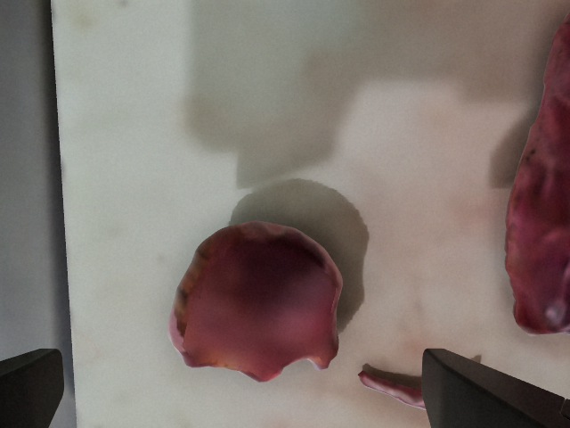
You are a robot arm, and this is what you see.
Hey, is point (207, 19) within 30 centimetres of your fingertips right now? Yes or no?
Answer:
yes
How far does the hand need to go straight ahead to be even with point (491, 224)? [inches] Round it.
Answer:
3
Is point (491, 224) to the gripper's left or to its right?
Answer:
right
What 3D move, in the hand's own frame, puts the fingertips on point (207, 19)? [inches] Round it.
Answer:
left by 1, up by 3, forward by 3
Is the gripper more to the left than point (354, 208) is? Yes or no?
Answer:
yes
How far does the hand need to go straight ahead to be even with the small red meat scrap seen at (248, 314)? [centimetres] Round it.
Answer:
4
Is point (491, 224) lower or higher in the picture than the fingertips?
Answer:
higher
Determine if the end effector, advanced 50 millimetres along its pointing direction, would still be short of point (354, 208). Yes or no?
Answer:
yes
